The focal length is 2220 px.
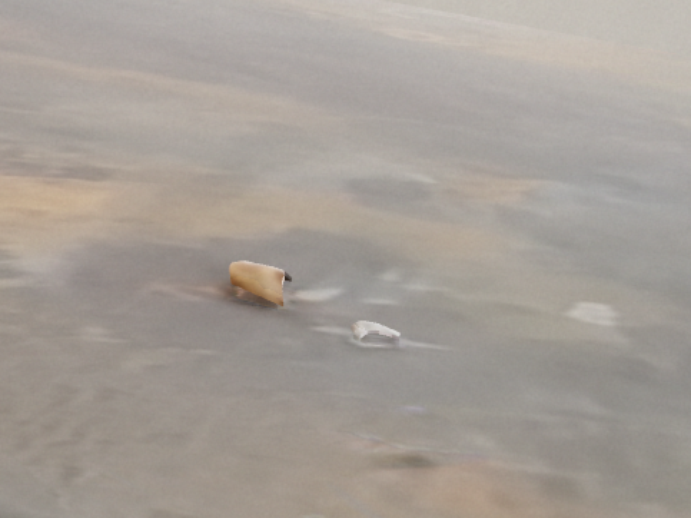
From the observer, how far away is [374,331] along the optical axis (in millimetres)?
376

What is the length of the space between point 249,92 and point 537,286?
18.3 centimetres

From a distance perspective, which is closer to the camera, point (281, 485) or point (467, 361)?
point (281, 485)

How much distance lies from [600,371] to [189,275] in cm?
7.6

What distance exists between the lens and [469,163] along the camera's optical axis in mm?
549

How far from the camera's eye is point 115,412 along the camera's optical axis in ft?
1.049

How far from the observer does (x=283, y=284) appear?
16.00 inches

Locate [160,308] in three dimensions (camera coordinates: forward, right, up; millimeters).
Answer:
(377, -31, -8)

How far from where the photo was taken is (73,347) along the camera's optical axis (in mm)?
348

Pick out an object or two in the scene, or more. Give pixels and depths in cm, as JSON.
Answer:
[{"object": "curved wood chip", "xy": [271, 291], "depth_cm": 38.8}]

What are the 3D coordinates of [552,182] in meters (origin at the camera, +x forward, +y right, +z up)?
(0.543, 0.050, 0.019)

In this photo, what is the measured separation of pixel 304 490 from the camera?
0.301 meters

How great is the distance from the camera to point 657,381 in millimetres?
383

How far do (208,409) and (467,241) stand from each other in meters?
0.147

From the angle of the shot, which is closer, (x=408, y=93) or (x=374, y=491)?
(x=374, y=491)

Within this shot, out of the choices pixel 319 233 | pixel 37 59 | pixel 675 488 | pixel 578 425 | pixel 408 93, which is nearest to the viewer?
pixel 675 488

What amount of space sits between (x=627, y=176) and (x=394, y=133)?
60 millimetres

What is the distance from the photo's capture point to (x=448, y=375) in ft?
1.200
